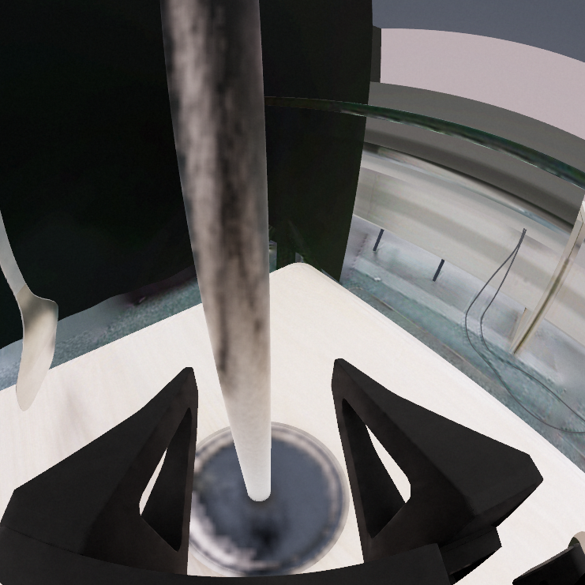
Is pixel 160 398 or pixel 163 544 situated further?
pixel 160 398

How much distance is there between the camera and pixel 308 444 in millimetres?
245

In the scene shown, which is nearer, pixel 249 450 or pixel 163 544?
pixel 163 544

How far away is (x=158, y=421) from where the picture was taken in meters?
0.063

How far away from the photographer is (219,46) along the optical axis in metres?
0.034

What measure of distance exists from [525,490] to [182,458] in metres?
0.091

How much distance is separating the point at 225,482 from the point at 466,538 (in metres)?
0.204

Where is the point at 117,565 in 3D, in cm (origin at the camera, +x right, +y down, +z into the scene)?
(-2.1, 3.7, 2.4)

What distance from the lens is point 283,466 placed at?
216 mm

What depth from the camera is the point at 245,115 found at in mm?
44

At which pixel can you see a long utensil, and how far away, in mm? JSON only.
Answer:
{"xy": [43, 339], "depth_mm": 181}

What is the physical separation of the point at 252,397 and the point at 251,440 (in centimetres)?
3.5

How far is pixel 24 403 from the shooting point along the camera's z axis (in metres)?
0.174

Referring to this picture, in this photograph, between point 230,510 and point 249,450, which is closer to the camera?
point 249,450

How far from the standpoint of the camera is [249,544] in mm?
167

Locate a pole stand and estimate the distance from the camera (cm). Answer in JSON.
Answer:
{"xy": [211, 35], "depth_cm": 3.3}

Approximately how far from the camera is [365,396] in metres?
0.078

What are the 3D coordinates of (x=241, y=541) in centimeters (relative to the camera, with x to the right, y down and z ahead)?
(-2.9, 18.0, 16.8)

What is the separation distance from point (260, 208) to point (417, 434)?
56 millimetres
